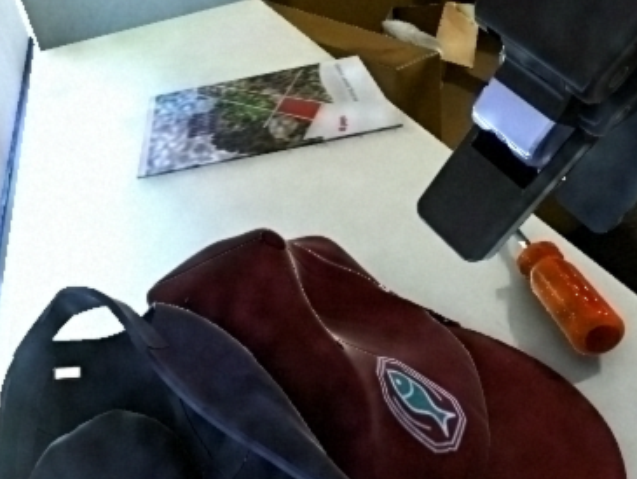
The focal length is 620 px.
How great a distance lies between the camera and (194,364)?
223mm

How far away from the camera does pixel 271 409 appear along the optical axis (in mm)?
215

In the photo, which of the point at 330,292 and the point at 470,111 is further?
the point at 470,111

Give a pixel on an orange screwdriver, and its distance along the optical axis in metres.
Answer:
(545, 263), 0.405 metres

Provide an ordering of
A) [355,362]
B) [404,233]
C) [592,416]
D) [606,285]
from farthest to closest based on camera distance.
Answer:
[404,233]
[606,285]
[592,416]
[355,362]

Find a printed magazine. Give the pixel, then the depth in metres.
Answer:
(262, 118), 0.701 metres

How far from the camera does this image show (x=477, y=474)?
296 millimetres

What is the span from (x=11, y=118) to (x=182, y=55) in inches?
13.07

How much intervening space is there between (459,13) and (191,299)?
1.36 m

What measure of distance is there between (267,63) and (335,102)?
0.19 m

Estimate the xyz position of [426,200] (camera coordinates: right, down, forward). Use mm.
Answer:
(26, -9, 152)

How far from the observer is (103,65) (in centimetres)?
95.1

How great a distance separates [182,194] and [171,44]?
19.36 inches

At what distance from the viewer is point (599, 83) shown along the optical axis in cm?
10.4

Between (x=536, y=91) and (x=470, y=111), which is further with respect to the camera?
(x=470, y=111)

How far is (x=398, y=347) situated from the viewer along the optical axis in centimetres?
34.0

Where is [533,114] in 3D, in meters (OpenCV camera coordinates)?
(0.041, -0.024, 0.123)

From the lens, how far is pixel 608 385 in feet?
1.18

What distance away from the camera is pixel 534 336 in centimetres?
39.5
